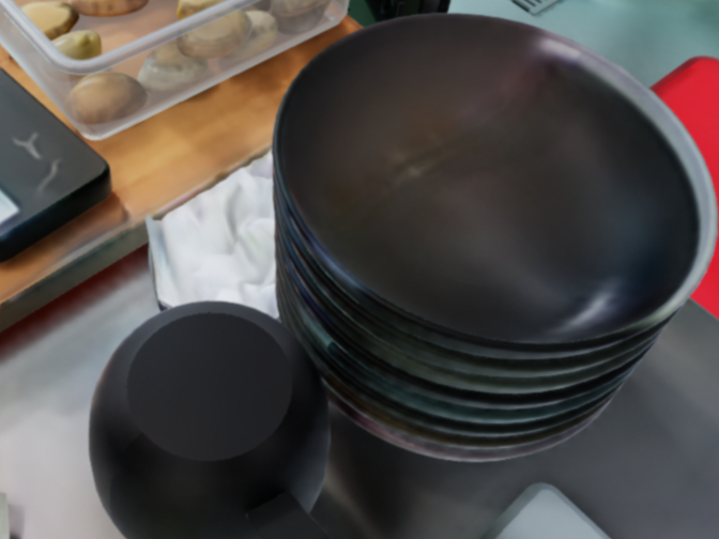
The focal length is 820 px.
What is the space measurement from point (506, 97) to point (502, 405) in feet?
0.594

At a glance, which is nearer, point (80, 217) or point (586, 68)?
point (586, 68)

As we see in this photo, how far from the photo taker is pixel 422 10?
4.987 ft

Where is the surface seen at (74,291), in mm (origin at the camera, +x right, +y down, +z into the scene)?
(-183, 14, 516)

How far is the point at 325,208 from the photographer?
1.312ft

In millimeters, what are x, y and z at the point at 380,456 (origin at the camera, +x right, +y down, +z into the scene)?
(12, 109, 482)

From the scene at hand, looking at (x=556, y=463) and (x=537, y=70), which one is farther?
(x=556, y=463)

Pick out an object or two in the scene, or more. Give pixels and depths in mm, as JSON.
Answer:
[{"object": "black round container", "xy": [185, 440], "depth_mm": 334}]

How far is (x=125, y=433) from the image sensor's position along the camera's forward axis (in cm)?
33.5

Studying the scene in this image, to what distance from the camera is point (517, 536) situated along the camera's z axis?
43.6cm

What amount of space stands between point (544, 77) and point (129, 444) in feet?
0.954

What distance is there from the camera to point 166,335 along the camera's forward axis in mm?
361

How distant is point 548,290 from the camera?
0.403m

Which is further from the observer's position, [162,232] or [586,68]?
[162,232]

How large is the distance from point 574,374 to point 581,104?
6.47 inches

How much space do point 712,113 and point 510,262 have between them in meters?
0.968

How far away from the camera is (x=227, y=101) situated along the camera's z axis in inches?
22.73

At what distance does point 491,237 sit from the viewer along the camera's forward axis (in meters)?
0.419
